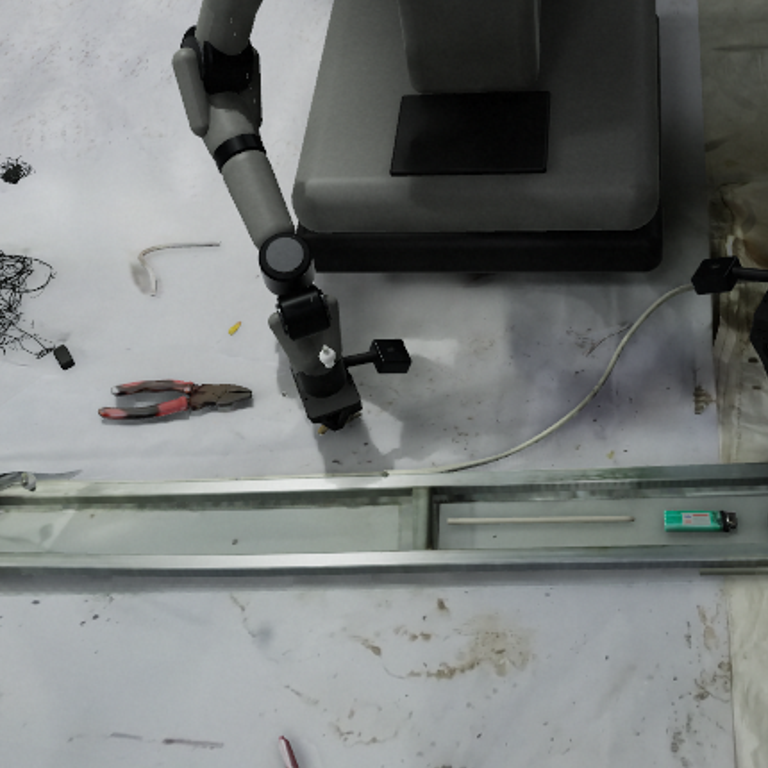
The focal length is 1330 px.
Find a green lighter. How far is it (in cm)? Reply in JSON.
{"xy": [713, 522], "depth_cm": 152.3}
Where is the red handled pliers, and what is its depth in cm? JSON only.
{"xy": [195, 395], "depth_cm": 177.4}
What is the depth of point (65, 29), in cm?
238.2
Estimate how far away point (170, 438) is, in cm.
175.8
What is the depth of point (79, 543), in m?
1.669
